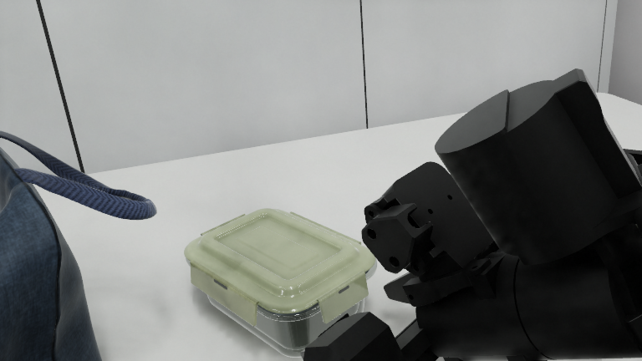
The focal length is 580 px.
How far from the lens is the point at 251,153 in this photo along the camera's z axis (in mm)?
799

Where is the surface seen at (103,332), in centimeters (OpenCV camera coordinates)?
(-17.4, 12.1, 46.5)

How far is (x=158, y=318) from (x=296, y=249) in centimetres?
13.3

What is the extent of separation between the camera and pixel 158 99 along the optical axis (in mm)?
770

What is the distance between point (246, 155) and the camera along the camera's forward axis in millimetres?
792

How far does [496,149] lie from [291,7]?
59.6cm

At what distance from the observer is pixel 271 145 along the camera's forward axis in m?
0.82

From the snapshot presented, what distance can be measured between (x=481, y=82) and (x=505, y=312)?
66.0 centimetres

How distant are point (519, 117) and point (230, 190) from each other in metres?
0.50

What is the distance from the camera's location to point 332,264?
1.362 feet

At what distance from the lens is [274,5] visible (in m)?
0.77

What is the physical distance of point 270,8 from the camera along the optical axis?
0.77 meters

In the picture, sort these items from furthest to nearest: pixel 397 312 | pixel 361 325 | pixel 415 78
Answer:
1. pixel 415 78
2. pixel 397 312
3. pixel 361 325

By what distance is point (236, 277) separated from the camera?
0.42m

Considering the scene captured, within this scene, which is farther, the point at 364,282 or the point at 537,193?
the point at 364,282

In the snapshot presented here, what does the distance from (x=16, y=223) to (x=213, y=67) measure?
1.690 ft

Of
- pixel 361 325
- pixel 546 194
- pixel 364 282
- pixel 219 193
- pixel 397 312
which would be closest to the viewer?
pixel 546 194

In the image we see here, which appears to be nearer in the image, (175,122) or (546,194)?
(546,194)

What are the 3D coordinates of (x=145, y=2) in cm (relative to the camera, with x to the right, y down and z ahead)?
(-21.8, -22.2, 72.4)

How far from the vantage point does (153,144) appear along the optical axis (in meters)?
0.79

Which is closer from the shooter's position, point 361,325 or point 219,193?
point 361,325

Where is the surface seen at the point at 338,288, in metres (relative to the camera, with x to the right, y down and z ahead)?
(0.012, 0.075, 0.401)

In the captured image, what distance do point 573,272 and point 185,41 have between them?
2.017 feet
